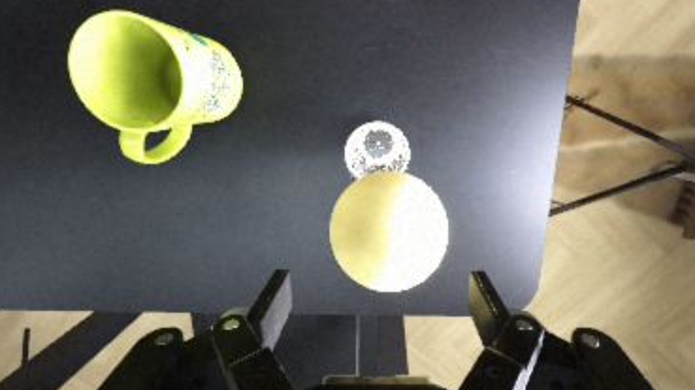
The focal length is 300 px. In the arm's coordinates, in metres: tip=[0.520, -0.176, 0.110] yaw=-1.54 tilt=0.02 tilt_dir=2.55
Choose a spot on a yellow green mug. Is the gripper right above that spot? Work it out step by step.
Yellow green mug: pixel (113, 78)
Going straight down, the gripper lands at: (381, 219)
Error right in the picture ≈ -0.225 m
Error up in the picture ≈ 0.106 m
Picture right, in the arm's axes = (cos(yaw), sin(yaw)) = (cos(-1.54), sin(-1.54)) = (0.031, -1.000)
Picture up, in the arm's axes = (-sin(yaw), cos(yaw)) = (1.000, 0.031)
Move = error right * picture right + error up * picture up = -0.225 * (0.031, -1.000) + 0.106 * (1.000, 0.031) = (0.099, 0.228) m
New position = tip + move = (0.520, -0.176) + (0.099, 0.228) = (0.619, 0.052) m
Length of the move = sqrt(0.099^2 + 0.228^2) = 0.249 m
Lined up (within 0.02 m)? 0.249 >= 0.02, so no
